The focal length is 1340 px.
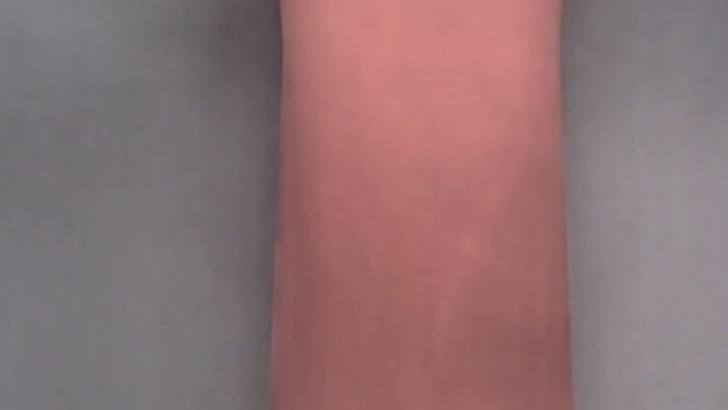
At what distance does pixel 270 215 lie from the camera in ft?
0.447

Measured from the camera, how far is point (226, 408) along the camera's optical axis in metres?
0.143

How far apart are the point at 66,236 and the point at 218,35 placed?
0.084 ft

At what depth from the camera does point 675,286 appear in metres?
0.144

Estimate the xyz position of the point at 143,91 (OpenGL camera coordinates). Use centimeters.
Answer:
(-2.1, 1.1, -13.1)

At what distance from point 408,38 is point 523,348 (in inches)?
1.08

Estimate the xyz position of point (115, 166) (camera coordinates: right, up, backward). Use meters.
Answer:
(-0.024, 0.004, -0.133)

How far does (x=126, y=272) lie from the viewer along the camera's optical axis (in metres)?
0.136

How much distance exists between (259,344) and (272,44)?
1.26 inches

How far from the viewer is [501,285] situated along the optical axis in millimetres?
109

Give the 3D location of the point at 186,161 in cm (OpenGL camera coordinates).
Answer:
(-1.8, 0.4, -13.3)

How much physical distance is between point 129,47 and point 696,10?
5.6 centimetres

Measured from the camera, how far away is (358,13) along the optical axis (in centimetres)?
10.3

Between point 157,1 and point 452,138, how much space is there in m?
0.037

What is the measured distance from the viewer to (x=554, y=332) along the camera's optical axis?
11.2cm

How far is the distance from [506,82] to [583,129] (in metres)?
0.033

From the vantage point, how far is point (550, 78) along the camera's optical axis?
107 mm

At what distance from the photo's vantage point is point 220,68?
131 mm
